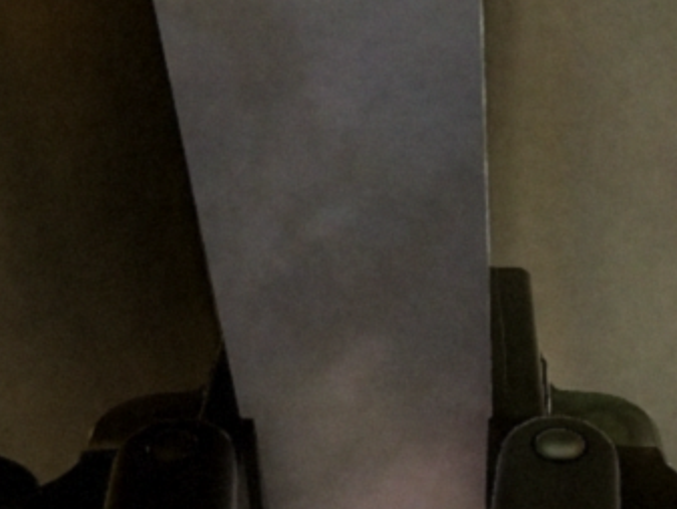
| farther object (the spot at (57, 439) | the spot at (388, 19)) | spot at (57, 439) |
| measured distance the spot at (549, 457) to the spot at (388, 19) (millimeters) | 46 |
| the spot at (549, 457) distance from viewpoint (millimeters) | 116 |
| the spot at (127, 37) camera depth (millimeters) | 259 |
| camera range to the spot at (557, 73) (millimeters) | 259 |
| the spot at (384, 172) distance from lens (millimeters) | 108 |
